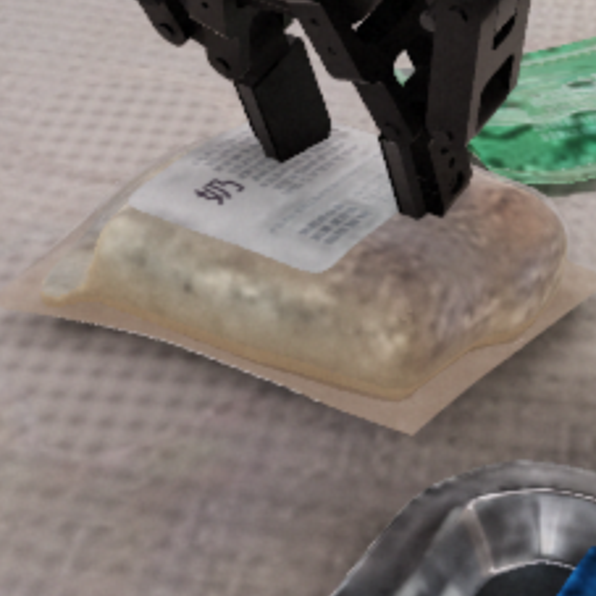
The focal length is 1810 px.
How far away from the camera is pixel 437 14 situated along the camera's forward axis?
1.360 feet

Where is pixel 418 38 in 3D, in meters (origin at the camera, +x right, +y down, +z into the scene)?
(0.031, -0.067, 0.463)

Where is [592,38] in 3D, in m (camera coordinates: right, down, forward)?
(0.113, -0.100, 0.689)

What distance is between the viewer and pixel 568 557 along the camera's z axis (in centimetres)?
42.7

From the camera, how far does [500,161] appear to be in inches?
23.62

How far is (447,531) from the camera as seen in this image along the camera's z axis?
1.373 feet

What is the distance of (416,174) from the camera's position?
1.590ft

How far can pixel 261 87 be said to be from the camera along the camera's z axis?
0.499 meters

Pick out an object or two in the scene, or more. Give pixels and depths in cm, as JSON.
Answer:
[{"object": "packaged food", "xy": [316, 234], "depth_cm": 48.6}]

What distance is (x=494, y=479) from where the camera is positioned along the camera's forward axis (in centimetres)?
43.5

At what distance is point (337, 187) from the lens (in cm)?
50.7
